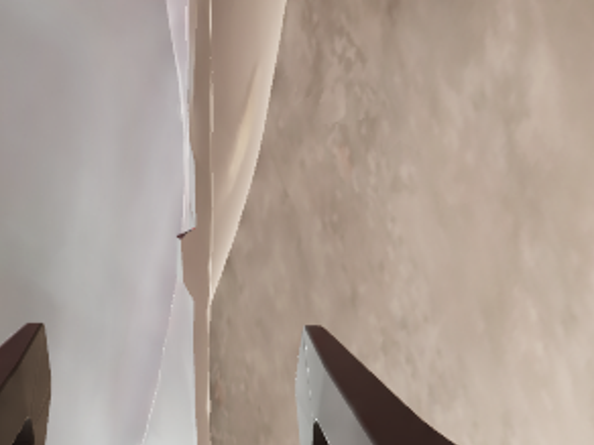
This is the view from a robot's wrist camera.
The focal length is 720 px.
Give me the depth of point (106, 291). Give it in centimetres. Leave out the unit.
37.7
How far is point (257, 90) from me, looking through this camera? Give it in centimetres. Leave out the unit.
20.1
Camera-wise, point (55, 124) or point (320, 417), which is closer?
point (320, 417)
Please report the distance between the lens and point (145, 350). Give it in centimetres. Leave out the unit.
35.1
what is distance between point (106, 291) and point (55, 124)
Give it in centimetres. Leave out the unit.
9.3
